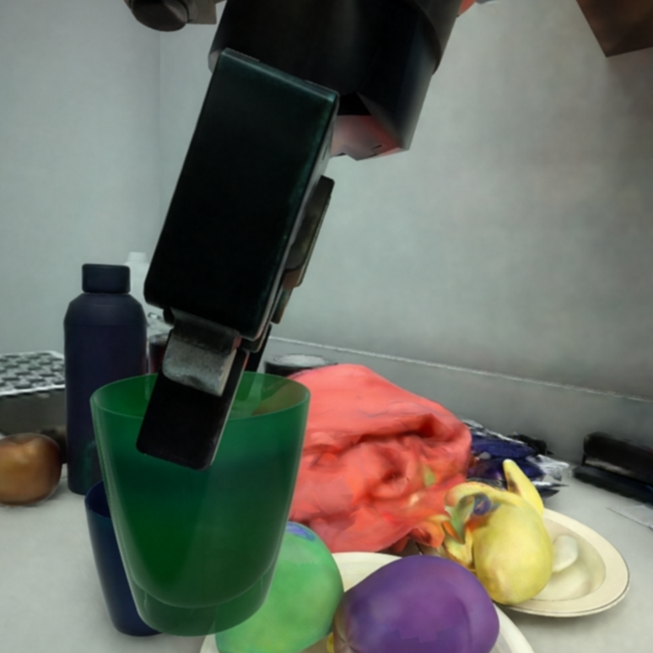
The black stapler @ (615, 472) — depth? around 53.0 centimetres
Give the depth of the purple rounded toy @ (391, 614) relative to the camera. around 22.2 centimetres
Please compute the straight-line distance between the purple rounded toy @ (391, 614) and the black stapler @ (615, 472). around 43.3 centimetres
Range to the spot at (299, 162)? around 10.4 centimetres
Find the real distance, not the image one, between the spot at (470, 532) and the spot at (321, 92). around 31.5 centimetres
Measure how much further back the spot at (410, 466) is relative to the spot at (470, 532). around 9.3 centimetres
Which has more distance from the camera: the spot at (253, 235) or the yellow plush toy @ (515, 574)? the yellow plush toy @ (515, 574)
